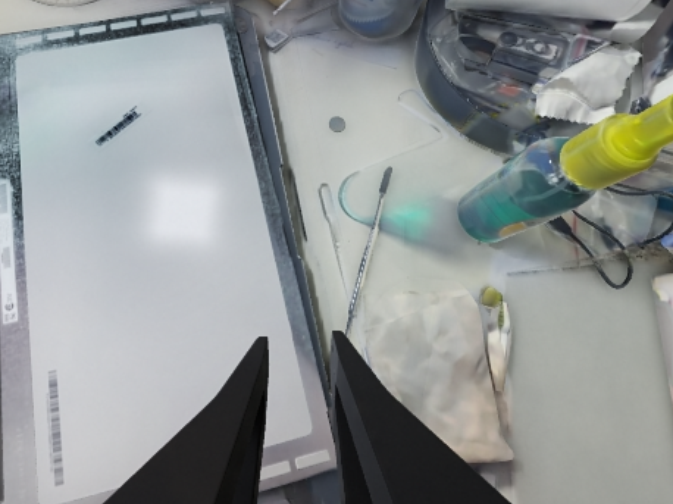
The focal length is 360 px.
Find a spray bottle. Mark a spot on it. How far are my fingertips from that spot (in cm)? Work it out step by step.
Where the fingertips would meet: at (299, 351), depth ≈ 11.0 cm
Spray bottle: at (537, 168), depth ≈ 19.8 cm
Forward = object depth - fingertip depth = 19.8 - 11.0 = 8.8 cm
Right of the fingertips ≈ 13.1 cm
Down from the fingertips ≈ -6.8 cm
Straight-line distance = sqrt(forward^2 + right^2 + down^2) = sqrt(8.8^2 + 13.1^2 + (-6.8)^2) = 17.2 cm
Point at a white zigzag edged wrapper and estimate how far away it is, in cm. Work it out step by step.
Location: (576, 87)
Edges: (547, 116), (634, 66)
Apparent size = sqrt((634 - 547)^2 + (116 - 66)^2) = 100 px
Real size ≈ 7.0 cm
Depth = focal length * real size / apparent size = 360 * 7.0 / 100 = 25.2 cm
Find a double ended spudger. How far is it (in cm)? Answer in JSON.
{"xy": [381, 190], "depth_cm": 28.4}
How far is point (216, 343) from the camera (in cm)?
23.4
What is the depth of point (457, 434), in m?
0.229
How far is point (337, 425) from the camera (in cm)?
9.2
